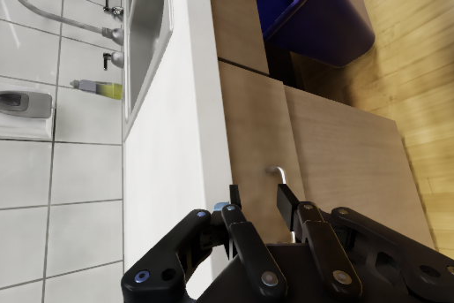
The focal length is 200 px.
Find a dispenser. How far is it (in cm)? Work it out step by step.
Location: (23, 104)
Edge pixels: (15, 116), (18, 91)
Size in pixels = √((18 − 15)² + (116 − 91)²) = 25 px
Actual size ≈ 7.1 cm
Distance from the camera = focal length × actual size / size in pixels = 200 × 7.1 / 25 = 56.8 cm
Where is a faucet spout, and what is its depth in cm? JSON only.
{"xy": [33, 8], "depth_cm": 63.3}
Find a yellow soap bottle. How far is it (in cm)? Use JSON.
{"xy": [97, 88], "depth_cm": 70.7}
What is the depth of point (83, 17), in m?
0.793
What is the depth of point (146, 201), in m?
0.410
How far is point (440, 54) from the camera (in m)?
0.660
